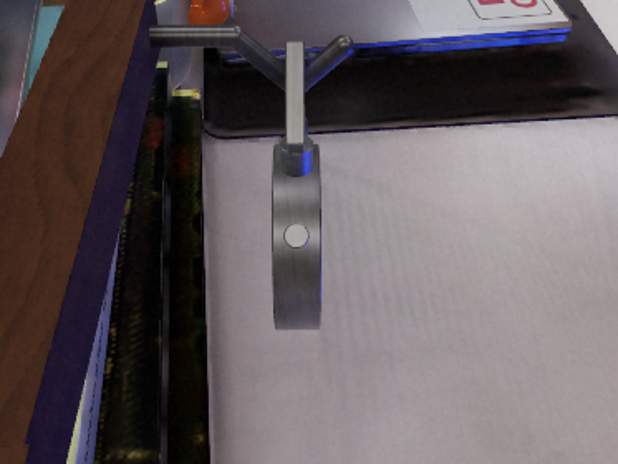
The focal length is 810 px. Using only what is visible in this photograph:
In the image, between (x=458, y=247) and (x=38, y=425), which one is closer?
(x=38, y=425)

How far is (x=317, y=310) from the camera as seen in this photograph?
0.169 m

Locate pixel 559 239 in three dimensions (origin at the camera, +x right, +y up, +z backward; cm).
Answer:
(12.9, -0.4, -41.2)

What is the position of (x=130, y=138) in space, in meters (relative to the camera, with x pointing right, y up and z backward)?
(-0.028, 0.015, -0.128)

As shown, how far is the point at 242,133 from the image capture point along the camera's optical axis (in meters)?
0.471

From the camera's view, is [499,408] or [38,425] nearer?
[38,425]

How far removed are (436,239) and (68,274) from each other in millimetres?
331

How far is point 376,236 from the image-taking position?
0.414 meters

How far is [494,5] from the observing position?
553 mm

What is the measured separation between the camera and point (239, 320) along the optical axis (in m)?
0.375

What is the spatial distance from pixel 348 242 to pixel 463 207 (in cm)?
6.8

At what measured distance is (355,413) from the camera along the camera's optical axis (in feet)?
1.112

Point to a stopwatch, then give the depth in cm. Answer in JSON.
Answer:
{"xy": [304, 191], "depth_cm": 16.4}

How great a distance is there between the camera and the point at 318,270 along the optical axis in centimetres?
16.3

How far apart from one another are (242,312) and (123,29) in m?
0.254

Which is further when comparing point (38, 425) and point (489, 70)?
point (489, 70)

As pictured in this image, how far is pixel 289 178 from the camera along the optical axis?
166 mm

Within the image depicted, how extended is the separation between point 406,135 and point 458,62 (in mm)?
84
